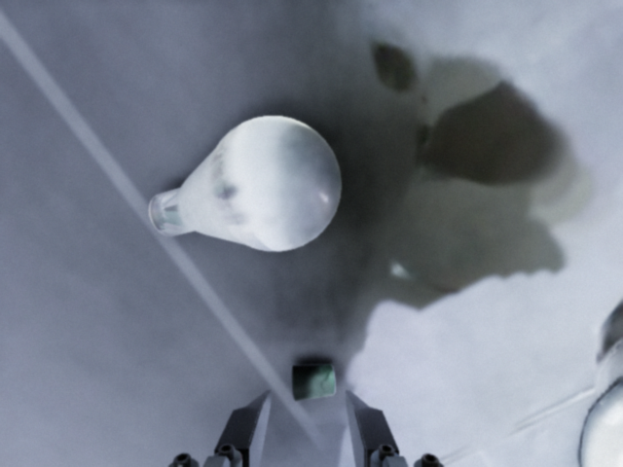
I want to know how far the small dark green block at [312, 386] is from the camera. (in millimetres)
179 millimetres
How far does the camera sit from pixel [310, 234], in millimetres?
127 millimetres
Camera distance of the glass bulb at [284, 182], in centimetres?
11.1 centimetres
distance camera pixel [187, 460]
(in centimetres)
9.7 centimetres
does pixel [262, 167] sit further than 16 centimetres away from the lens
No
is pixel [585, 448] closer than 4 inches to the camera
No
